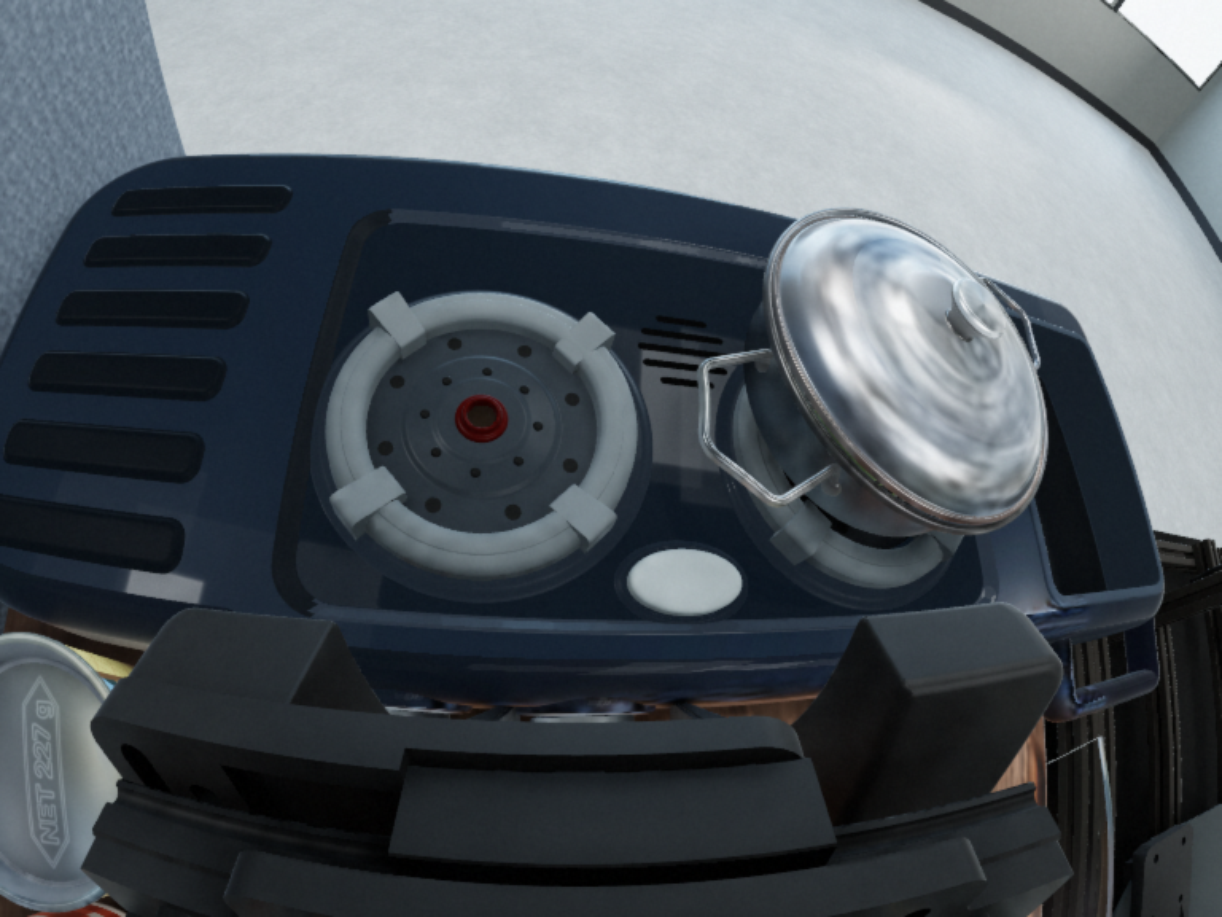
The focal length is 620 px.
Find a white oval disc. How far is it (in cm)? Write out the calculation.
Pixel: (664, 589)
Edge pixels: (684, 549), (684, 616)
Size in pixels = 616 − 549 = 67 px
Actual size ≈ 1.6 cm
Depth = focal length × actual size ÷ size in pixels = 620 × 1.6 ÷ 67 = 14.8 cm
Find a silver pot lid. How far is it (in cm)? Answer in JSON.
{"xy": [939, 351], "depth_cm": 12.7}
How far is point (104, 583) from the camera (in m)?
0.11
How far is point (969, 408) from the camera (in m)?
0.12
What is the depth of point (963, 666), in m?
0.05
